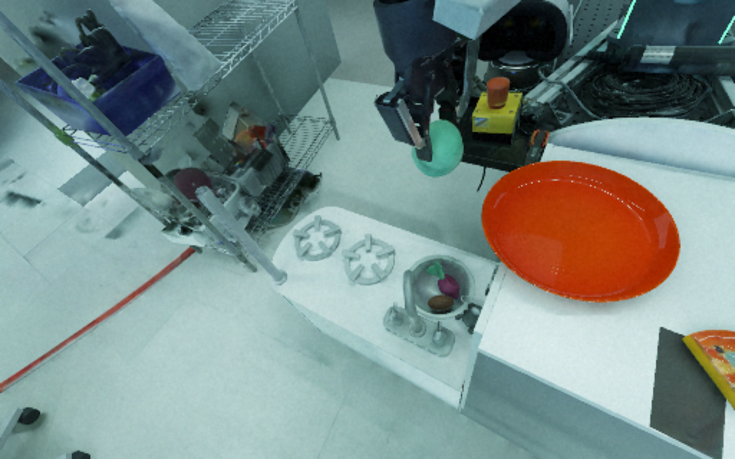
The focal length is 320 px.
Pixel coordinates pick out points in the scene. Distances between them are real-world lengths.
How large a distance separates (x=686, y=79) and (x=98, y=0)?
1.627m

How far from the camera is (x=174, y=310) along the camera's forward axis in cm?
140.0

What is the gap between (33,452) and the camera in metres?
1.167

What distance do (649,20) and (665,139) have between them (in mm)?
350

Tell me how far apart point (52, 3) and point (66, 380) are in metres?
1.380

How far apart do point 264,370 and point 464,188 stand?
3.673ft

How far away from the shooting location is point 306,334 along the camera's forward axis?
1215 millimetres

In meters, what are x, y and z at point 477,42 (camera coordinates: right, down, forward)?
(0.206, -0.352, 0.601)

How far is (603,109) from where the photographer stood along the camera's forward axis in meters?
0.585

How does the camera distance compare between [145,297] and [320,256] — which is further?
[145,297]

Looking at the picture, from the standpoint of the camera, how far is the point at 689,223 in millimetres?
336

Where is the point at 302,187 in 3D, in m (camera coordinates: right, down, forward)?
(-0.315, -0.204, 1.541)

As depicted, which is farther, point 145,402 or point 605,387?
point 145,402

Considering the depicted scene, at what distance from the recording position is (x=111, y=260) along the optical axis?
65.33 inches

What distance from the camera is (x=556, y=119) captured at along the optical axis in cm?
57.4

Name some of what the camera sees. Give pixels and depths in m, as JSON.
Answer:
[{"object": "emergency stop button", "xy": [491, 125], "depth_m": 0.582}, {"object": "magenta toy", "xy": [452, 286], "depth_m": 0.746}, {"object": "green toy", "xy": [448, 141], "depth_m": 0.376}, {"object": "red plate", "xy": [609, 238], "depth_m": 0.339}, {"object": "black cylinder", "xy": [669, 56], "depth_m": 0.534}]

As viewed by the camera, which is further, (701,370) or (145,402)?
(145,402)

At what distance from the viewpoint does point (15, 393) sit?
52.06 inches
